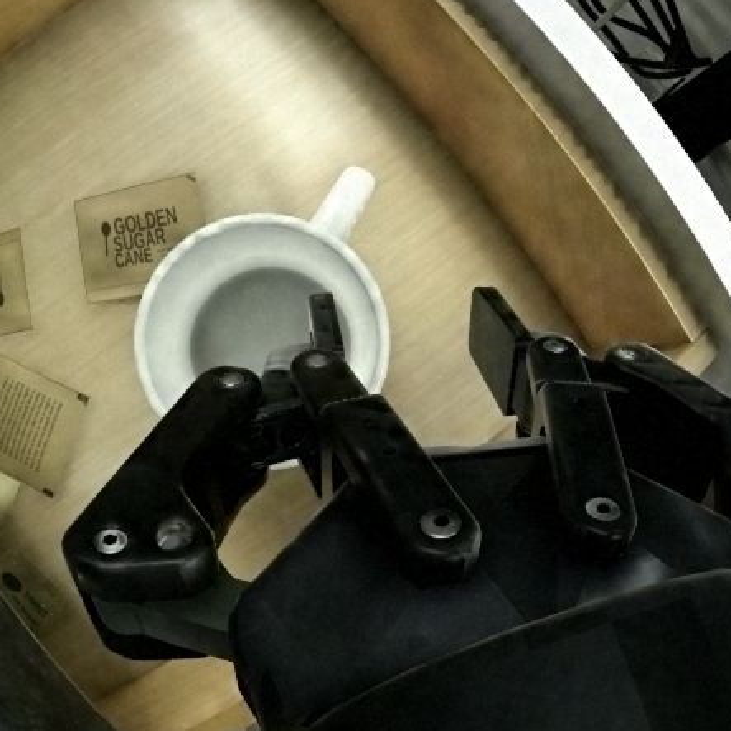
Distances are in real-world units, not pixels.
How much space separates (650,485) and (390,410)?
0.05m

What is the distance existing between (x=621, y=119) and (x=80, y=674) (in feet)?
1.12

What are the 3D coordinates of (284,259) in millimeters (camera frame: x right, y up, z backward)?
(-32, 42, -229)

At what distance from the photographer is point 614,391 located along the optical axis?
128 millimetres

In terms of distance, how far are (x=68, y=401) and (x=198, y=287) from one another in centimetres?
9.3

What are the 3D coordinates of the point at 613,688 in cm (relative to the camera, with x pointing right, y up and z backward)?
(2.0, -2.5, -3.9)

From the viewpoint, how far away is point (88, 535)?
80mm

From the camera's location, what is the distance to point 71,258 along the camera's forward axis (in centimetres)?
25.1

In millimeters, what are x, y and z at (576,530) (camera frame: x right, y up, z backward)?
(30, -24, -79)

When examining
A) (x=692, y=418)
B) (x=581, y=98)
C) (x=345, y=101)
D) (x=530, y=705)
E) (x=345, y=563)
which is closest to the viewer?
(x=530, y=705)

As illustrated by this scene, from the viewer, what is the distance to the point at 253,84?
0.26m

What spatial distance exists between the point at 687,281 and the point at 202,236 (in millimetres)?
173

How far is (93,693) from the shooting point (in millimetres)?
253

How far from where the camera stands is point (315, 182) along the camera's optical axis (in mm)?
265

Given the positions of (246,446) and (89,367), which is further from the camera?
(89,367)

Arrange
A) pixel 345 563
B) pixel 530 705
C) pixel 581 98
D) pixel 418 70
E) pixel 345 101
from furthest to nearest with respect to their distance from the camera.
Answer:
pixel 345 101
pixel 418 70
pixel 581 98
pixel 345 563
pixel 530 705

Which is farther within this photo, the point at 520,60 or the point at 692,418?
the point at 520,60

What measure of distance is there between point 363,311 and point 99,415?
0.14 metres

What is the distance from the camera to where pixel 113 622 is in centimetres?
8.2

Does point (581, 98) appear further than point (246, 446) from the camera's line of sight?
Yes

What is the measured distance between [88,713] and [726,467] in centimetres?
17.1

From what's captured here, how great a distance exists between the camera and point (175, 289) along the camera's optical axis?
0.620ft

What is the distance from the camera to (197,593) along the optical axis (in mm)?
81
